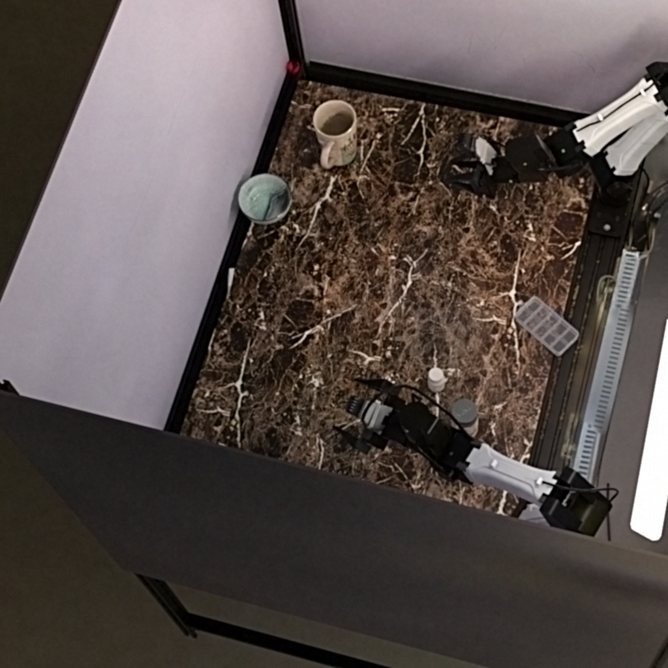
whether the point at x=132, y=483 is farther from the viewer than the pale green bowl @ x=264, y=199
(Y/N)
N
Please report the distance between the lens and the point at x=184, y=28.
2.65 m
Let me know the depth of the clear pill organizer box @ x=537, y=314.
3.06 m
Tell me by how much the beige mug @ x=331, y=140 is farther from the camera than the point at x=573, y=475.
0.66 m
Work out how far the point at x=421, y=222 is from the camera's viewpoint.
3.19 m
